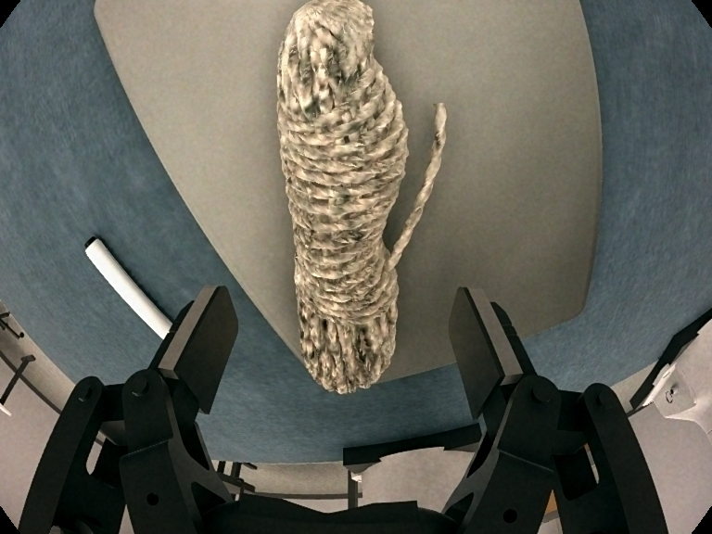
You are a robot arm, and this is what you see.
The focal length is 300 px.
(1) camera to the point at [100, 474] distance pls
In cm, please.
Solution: 4.5 cm
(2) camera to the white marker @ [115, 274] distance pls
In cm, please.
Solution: 15.6 cm
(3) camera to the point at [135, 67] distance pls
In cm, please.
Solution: 8.5 cm
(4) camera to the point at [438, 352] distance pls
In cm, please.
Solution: 19.0 cm
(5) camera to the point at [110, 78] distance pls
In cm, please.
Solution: 9.6 cm
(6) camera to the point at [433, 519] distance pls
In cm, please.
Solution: 3.6 cm
